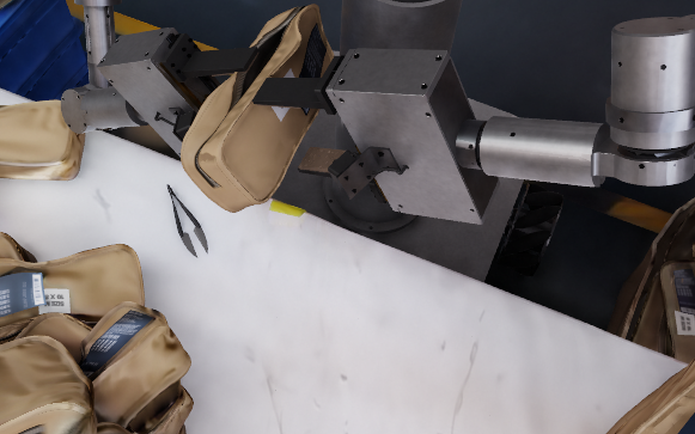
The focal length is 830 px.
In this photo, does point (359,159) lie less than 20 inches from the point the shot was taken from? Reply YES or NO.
NO

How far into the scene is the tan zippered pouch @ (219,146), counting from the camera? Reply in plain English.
The depth is 26.1 inches.

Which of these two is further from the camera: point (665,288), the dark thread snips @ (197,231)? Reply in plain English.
Point (665,288) is the more distant one.

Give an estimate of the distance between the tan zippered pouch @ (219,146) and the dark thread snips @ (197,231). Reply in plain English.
Around 13.1 inches, point to point.

